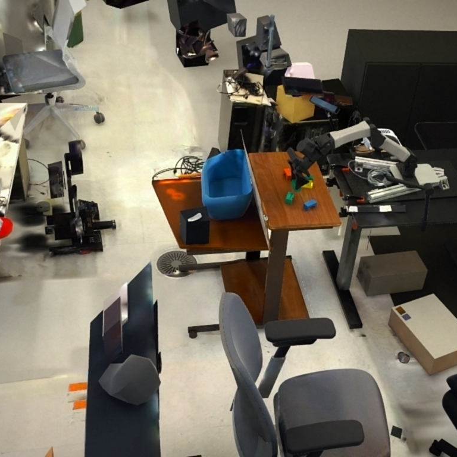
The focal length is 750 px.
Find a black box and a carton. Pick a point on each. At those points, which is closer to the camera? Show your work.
Black box: at (197, 228), depth: about 341.3 cm
Carton: at (379, 270), depth: about 414.5 cm
Comparison: 341.3 < 414.5
Closer: black box
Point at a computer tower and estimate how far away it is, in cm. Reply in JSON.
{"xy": [253, 109], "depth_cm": 468.6}
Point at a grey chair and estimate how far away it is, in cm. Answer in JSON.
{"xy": [331, 398], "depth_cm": 289.1}
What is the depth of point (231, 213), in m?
3.588
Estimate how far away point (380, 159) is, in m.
3.955
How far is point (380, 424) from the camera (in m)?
2.853
